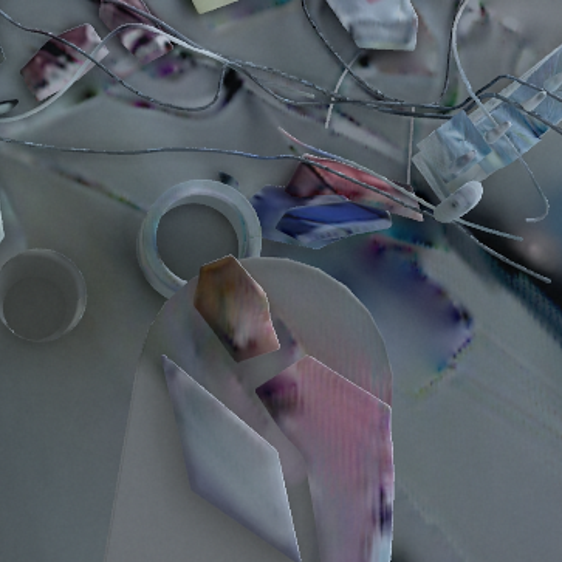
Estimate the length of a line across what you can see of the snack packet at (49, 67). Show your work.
True size: about 3.7 cm
Edges: (35, 54), (66, 83)
Size in pixels = sqrt((66 - 35)^2 + (83 - 54)^2) = 42 px
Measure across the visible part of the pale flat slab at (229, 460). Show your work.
True size: about 6.5 cm
Edges: (200, 496), (254, 432)
Size in pixels = sqrt((254 - 200)^2 + (496 - 432)^2) = 84 px
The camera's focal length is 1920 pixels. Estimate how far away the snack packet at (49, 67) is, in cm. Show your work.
Distance from the camera = focal length * true size / size in pixels = 1920 * 3.7 / 42 = 169.1 cm
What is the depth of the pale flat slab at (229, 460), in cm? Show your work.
Distance from the camera = focal length * true size / size in pixels = 1920 * 6.5 / 84 = 148.6 cm
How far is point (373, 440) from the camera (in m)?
1.482
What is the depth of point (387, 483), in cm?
148.0
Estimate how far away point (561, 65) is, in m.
1.609
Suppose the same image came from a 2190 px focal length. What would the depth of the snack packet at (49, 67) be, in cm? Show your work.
Distance from the camera = focal length * true size / size in pixels = 2190 * 3.7 / 42 = 192.9 cm
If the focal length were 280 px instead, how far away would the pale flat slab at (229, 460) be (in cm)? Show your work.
Distance from the camera = focal length * true size / size in pixels = 280 * 6.5 / 84 = 21.7 cm
